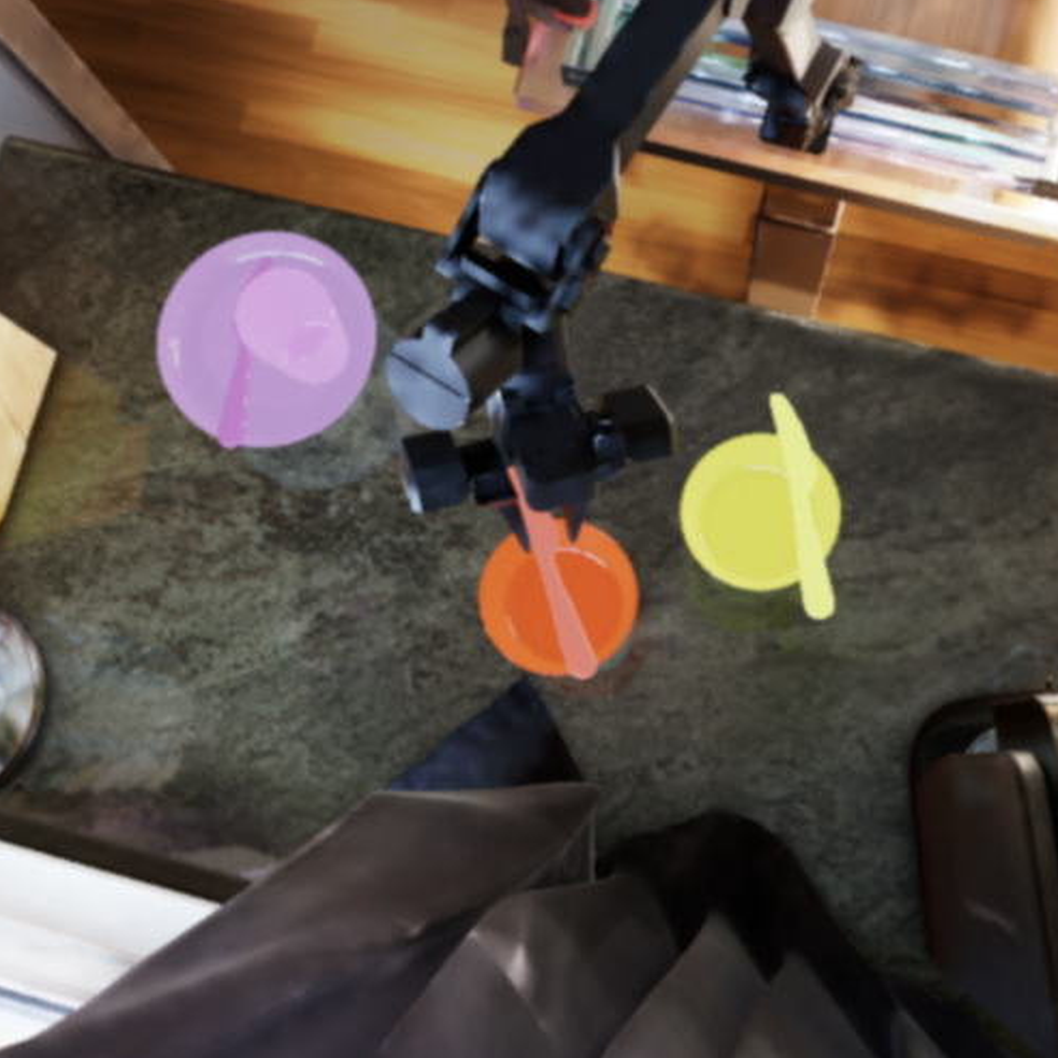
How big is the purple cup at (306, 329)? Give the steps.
True size ≈ 9.5 cm
Opposite edges: (243, 291), (348, 354)
Size in the image = √((348 − 243)² + (354 − 291)²) = 122 px
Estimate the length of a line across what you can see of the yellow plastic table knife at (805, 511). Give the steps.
True size ≈ 16.7 cm
Opposite edges: (787, 402), (823, 618)
Size in the image = √((823 − 787)² + (618 − 402)²) = 219 px
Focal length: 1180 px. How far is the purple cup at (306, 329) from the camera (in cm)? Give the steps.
Depth = focal length × true size / size in the image = 1180 × 9.5 / 122 = 91.9 cm
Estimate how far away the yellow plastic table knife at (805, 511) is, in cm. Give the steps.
Depth = focal length × true size / size in the image = 1180 × 16.7 / 219 = 90.0 cm
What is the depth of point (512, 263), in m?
0.720
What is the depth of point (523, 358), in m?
0.737
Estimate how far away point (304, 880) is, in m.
0.682
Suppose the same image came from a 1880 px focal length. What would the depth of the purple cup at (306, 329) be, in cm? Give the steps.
Depth = focal length × true size / size in the image = 1880 × 9.5 / 122 = 146.4 cm
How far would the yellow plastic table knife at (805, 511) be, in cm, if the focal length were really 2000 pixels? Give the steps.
Depth = focal length × true size / size in the image = 2000 × 16.7 / 219 = 152.5 cm
